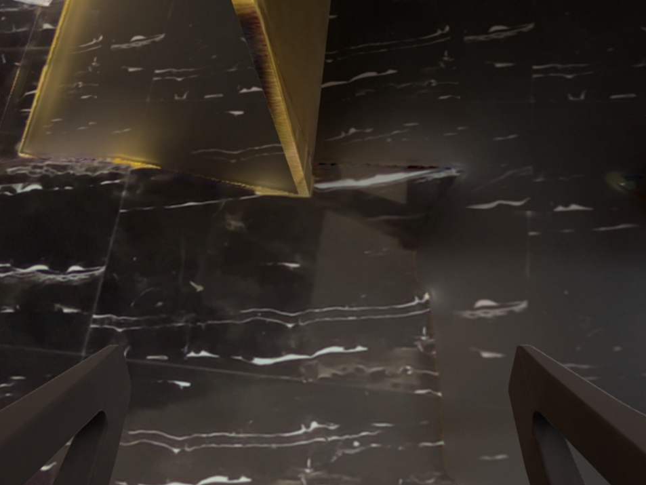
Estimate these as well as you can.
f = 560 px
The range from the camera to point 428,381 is 71.0 cm.
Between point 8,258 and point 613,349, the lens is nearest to point 613,349.
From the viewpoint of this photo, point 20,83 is 102.0 cm away.
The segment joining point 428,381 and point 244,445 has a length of 25.4 cm.
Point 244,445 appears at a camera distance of 73.4 cm.
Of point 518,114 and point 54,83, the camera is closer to point 518,114.
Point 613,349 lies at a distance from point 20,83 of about 105.7 cm.
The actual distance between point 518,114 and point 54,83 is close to 79.7 cm.
